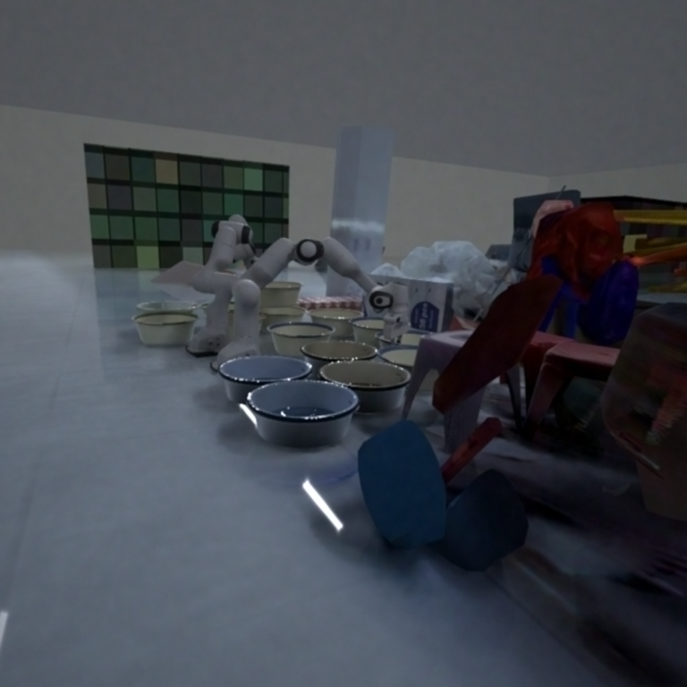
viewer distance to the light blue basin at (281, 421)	1.30 m
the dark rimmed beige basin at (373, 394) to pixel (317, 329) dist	1.05 m
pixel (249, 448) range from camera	1.36 m
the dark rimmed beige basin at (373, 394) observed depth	1.60 m
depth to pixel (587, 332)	1.93 m
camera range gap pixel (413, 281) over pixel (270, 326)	0.72 m
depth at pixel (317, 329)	2.59 m
